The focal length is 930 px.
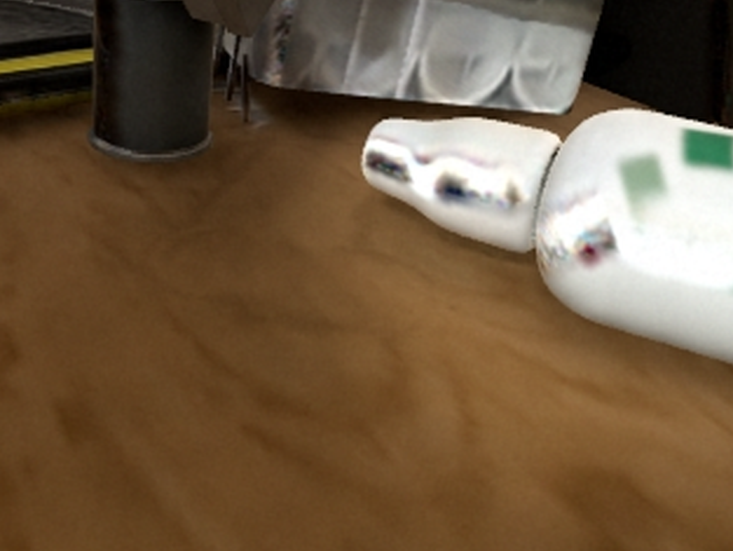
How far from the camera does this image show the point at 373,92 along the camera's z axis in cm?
20.1

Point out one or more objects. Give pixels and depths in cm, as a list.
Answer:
- thread spool [146,41]: 16.5 cm

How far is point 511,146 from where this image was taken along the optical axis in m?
0.137

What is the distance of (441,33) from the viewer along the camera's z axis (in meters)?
0.201

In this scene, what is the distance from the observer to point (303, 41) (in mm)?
189

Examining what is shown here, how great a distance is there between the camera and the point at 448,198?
140 mm

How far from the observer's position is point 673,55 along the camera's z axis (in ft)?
0.752
